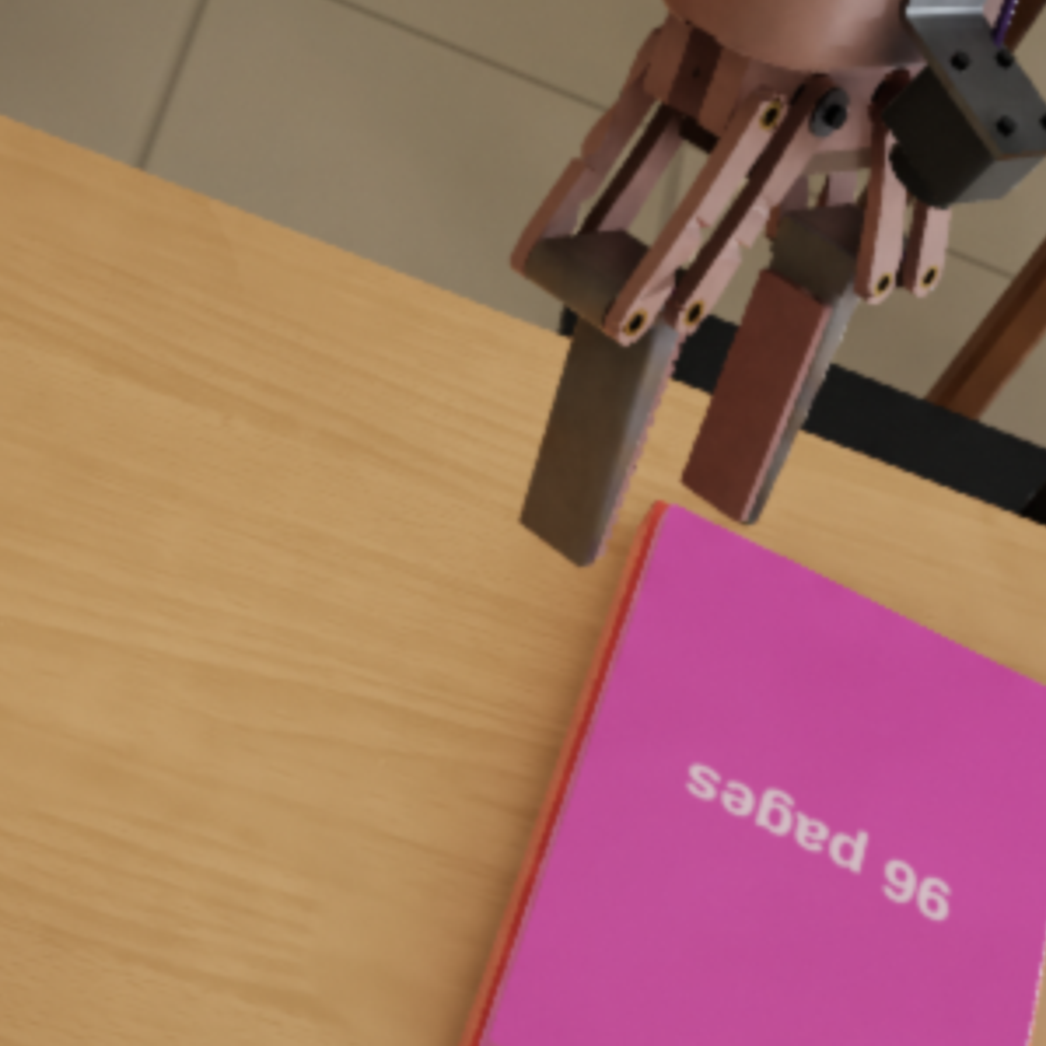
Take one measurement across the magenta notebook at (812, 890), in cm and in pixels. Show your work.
True span ≈ 14.7 cm
Edges: (561, 804), (1041, 969)
Span in the image = √((1041 - 561)² + (969 - 804)²) = 508 px
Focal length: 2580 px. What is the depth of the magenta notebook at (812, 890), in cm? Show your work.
Distance from the camera = focal length × true span / span in the image = 2580 × 14.7 / 508 = 74.7 cm
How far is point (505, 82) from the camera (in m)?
2.074
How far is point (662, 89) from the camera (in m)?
0.507
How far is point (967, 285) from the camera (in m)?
2.134
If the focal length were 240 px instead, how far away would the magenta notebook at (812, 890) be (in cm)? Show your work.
Distance from the camera = focal length × true span / span in the image = 240 × 14.7 / 508 = 6.9 cm
